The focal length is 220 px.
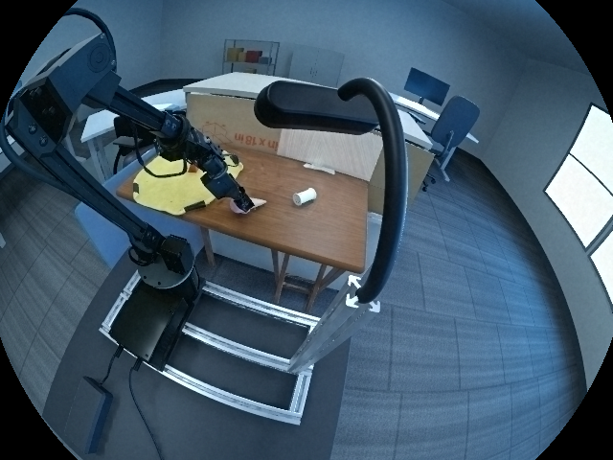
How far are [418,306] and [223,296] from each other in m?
1.225

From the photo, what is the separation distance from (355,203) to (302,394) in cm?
46.0

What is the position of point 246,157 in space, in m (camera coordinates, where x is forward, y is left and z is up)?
(0.637, 0.181, 0.219)

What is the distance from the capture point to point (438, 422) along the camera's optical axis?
0.702 meters

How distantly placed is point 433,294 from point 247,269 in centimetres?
118.6

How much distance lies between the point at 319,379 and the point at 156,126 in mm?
431

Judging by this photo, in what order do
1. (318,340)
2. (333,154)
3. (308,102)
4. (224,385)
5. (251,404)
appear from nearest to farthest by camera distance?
(308,102) < (318,340) < (251,404) < (224,385) < (333,154)

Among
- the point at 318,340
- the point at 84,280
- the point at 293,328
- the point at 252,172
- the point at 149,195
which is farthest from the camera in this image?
the point at 84,280

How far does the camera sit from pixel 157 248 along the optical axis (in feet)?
0.847

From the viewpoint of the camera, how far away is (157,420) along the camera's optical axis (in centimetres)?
20.5

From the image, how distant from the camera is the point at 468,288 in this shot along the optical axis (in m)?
1.364

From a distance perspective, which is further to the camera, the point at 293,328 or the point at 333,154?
the point at 333,154

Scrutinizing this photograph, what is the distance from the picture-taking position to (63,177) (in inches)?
3.59

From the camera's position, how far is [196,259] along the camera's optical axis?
1.142m

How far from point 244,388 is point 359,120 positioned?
0.386m

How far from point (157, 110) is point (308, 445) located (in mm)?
495

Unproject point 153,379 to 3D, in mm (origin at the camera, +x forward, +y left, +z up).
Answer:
(252, 254, -248)

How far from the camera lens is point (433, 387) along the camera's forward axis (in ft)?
2.774

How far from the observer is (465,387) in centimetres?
83.6

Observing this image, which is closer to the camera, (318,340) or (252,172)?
(318,340)

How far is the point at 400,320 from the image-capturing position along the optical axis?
3.666 feet

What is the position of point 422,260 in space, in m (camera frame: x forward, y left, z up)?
(1.479, -0.853, -0.221)

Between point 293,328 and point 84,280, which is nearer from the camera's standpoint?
point 293,328
